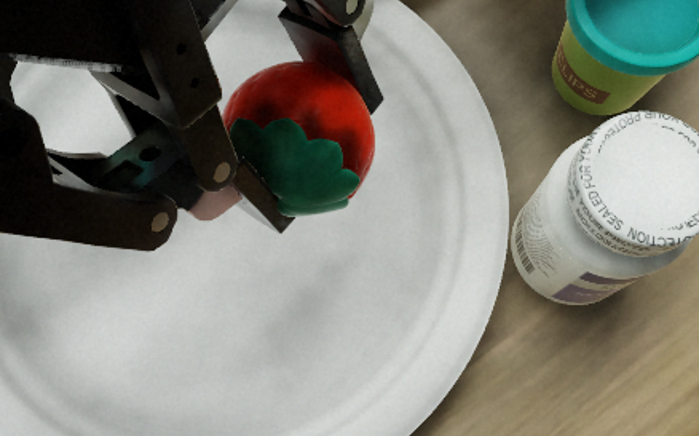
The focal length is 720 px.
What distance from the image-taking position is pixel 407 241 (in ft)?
0.92

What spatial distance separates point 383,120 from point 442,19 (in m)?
0.05

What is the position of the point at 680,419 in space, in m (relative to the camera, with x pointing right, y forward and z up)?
(0.120, 0.260, -0.073)

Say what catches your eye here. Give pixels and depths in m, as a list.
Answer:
- red strawberry (319, 136): 0.190 m

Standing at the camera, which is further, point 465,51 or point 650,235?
point 465,51

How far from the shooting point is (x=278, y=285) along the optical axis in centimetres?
27.5

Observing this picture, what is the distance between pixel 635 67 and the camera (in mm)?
241

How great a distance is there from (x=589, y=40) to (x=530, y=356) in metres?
0.11

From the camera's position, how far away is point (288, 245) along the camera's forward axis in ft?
0.92

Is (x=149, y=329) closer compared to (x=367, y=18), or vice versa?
(x=367, y=18)

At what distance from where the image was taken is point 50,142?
0.29 m

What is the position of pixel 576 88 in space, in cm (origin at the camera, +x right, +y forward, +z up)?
(8.8, 28.0, 5.0)

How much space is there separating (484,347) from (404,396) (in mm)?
42

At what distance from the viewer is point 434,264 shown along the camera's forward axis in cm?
26.8

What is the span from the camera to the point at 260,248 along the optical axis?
0.28m

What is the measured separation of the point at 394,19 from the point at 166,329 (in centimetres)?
14.9

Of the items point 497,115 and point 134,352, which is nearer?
point 134,352

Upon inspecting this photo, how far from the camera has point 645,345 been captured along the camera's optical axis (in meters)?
0.27
